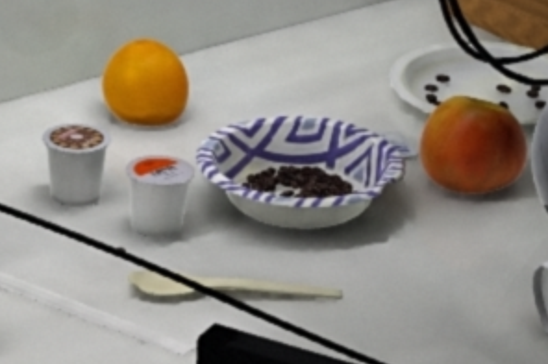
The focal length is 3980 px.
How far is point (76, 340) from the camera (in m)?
2.71
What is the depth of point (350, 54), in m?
3.16
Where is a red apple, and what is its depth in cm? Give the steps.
Pixel: (480, 143)
Endpoints: (420, 135), (527, 158)
Span in the image = sqrt((527 - 420)**2 + (158 - 135)**2) = 109 px
Actual span ~ 8.0 cm
Distance = focal length * actual span / span in the image = 3980 * 8.0 / 109 = 292.1 cm
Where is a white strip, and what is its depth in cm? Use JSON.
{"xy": [73, 305], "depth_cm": 275.0}
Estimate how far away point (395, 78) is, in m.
3.08
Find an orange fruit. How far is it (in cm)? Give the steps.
Pixel: (161, 97)
Endpoints: (102, 82), (188, 82)
Span in the image = 188 - 102 = 86 px
Actual span ~ 6.5 cm
Distance = focal length * actual span / span in the image = 3980 * 6.5 / 86 = 300.8 cm
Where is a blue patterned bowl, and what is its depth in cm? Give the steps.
Pixel: (336, 150)
Endpoints: (202, 172), (405, 172)
Span in the image = 405 - 202 = 203 px
Actual span ~ 14.7 cm
Distance = focal length * actual span / span in the image = 3980 * 14.7 / 203 = 288.2 cm
